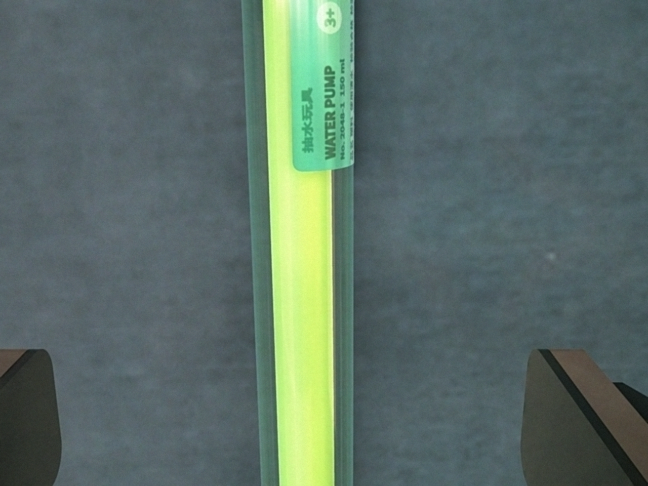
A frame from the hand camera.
please estimate depth for point x=634, y=263
Reply in plain English.
The photo places point x=634, y=263 at a depth of 0.213m.
How far off is point x=190, y=164 from whoever took this picture? Reply in plain English.
The camera sees point x=190, y=164 at a depth of 0.205m.
Straight-line distance, point x=634, y=263 to point x=421, y=481? Reply in plain English.
The Euclidean distance from point x=634, y=263 to point x=421, y=481 measures 0.099m.
how far is point x=363, y=381 from point x=80, y=56 in real life
Reply in plain English.
The real-world distance between point x=80, y=56 and point x=363, y=381 is approximately 0.129m.
Give me the depth of point x=5, y=230. Reply in plain English.
Seen from the camera, point x=5, y=230 lies at a depth of 0.211m.
Need the farther of point x=421, y=481 and point x=80, y=56 from the camera. Reply in plain English.
Depth comparison of point x=421, y=481 and point x=80, y=56: the farther is point x=421, y=481.
Where along the depth axis is point x=444, y=472, counting from the camera? Reply in plain English.
The camera is separated from point x=444, y=472 by 0.234m.
